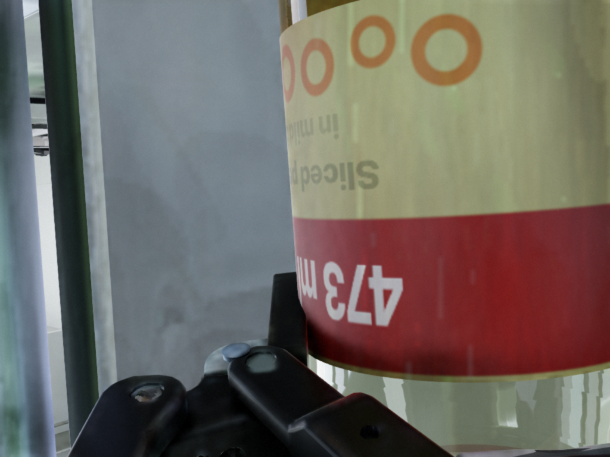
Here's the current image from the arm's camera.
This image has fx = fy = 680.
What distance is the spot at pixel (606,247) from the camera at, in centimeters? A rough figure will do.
11 centimetres.

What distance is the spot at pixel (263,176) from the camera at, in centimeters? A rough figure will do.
28 centimetres.

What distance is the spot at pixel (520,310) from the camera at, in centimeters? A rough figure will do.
11 centimetres.

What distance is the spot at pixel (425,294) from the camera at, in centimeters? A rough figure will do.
11 centimetres.

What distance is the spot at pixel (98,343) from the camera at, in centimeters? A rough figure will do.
23 centimetres.

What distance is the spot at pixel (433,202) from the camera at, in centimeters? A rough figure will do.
11 centimetres.

